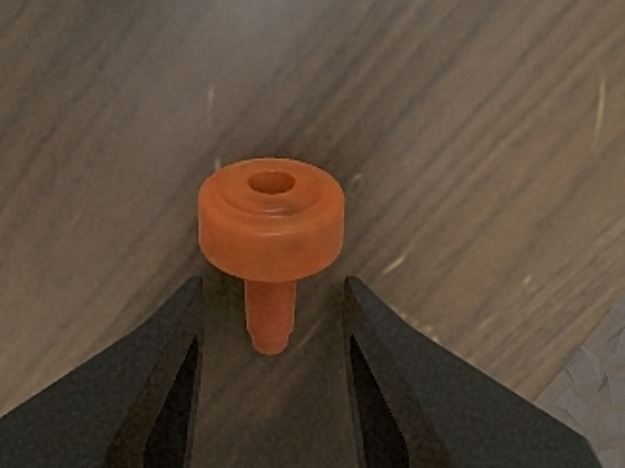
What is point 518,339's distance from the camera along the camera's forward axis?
0.558ft

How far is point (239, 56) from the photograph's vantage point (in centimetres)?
14.4

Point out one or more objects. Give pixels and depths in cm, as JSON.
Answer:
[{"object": "orange toy", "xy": [237, 218], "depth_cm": 12.4}]

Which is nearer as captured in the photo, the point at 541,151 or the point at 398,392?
the point at 398,392

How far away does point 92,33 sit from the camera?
0.140 metres

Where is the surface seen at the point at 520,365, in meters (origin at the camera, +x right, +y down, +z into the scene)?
(0.057, 0.036, 0.172)

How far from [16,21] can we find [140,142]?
0.041 meters

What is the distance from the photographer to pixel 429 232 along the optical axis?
0.160 m

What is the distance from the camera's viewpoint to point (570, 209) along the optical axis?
16.1cm

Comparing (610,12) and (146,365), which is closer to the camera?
(146,365)

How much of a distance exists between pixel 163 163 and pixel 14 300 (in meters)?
0.057

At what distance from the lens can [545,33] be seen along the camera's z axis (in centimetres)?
14.8

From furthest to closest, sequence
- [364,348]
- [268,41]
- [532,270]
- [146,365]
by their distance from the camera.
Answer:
[532,270]
[268,41]
[364,348]
[146,365]

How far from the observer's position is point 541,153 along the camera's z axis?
0.512ft

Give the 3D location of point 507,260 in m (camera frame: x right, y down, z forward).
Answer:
(0.052, 0.007, 0.164)

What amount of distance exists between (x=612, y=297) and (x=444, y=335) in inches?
1.81

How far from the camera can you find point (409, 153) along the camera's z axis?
15.4cm

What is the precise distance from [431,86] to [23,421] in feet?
0.382
